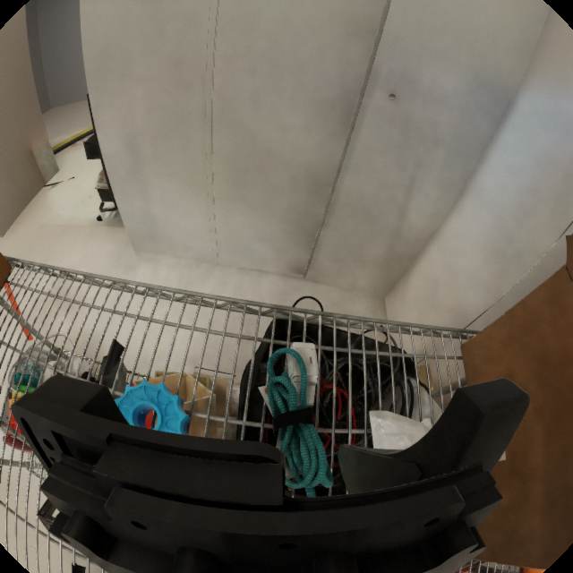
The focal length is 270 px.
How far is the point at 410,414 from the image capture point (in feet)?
1.05

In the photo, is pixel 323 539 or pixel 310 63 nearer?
pixel 323 539

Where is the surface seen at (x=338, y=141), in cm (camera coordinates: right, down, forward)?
(16.3, -44.9, 72.9)

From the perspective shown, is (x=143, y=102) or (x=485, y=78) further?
(x=143, y=102)

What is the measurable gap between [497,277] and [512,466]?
54.1 cm

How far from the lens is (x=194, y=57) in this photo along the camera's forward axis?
50.7 cm

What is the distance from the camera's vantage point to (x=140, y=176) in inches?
32.81

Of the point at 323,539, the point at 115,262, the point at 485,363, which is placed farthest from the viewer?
the point at 115,262

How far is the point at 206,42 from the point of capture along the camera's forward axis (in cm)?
47.3

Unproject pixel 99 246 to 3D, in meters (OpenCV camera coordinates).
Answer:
(-1.032, -0.220, 1.204)

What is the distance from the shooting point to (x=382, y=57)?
481 millimetres

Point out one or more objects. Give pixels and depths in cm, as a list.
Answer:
- teal cable [299, 386]: 24.8 cm

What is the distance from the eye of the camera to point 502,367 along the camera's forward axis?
248 millimetres

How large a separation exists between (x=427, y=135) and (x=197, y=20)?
0.73 metres

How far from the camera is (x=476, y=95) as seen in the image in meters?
0.47

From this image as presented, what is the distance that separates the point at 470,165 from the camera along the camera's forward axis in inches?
25.53

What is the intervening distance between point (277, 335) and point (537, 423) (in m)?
0.43

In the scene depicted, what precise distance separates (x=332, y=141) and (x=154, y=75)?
588mm
